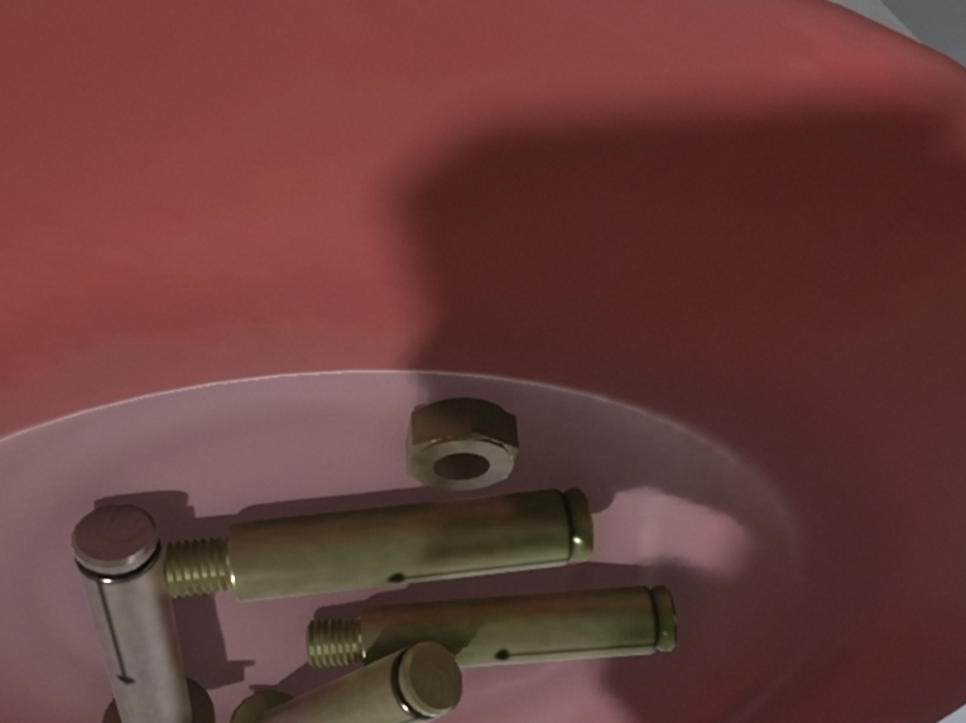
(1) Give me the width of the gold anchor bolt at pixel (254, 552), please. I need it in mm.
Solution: roughly 11 millimeters
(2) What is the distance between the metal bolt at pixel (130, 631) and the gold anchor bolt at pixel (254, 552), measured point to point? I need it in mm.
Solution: Around 21 millimeters.
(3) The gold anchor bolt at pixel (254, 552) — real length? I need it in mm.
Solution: 60 millimeters end to end.
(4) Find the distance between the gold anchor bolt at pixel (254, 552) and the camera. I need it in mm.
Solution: That's 125 millimeters.
